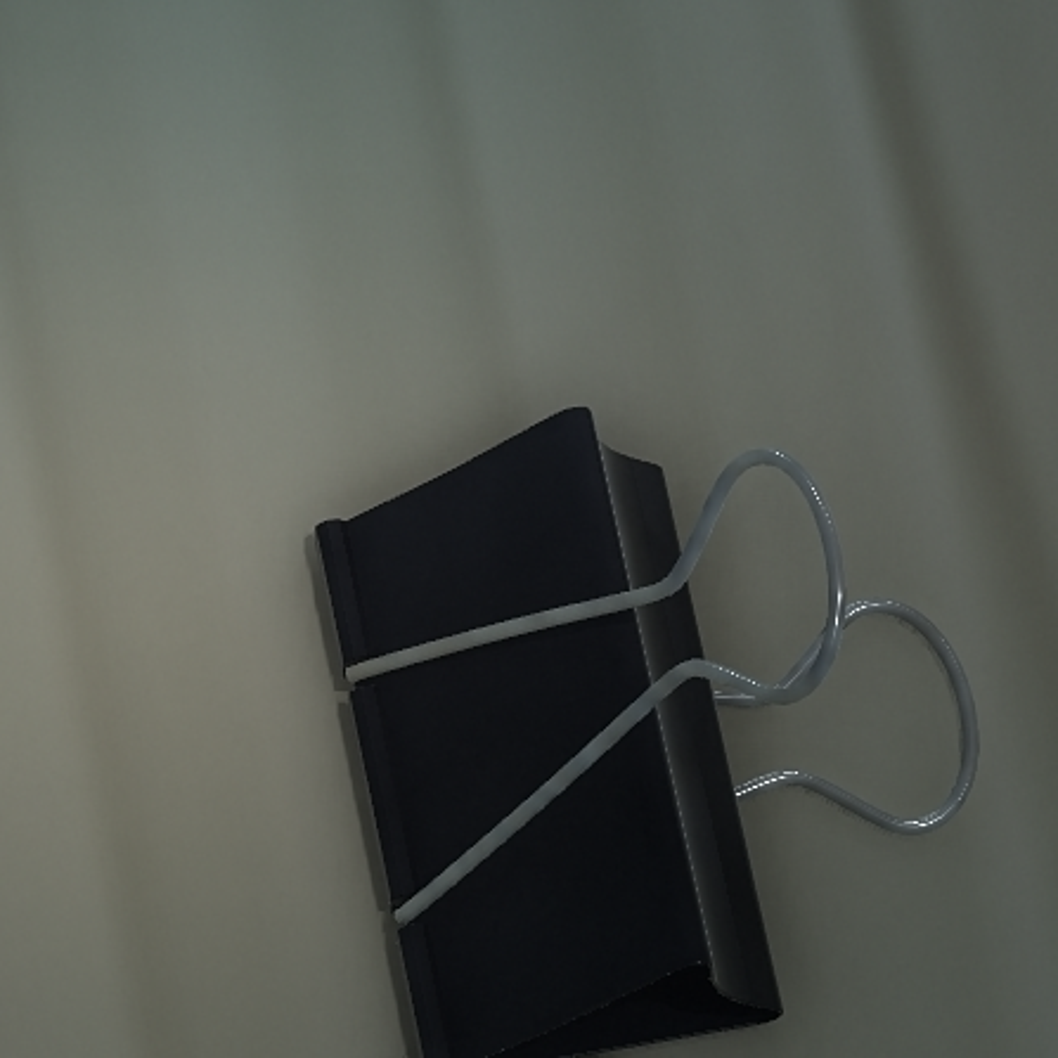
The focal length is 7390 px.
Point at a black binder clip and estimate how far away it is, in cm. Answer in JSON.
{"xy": [545, 796], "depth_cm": 60.2}
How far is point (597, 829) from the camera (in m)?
0.603
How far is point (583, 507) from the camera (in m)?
0.610
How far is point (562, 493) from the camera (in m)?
0.611
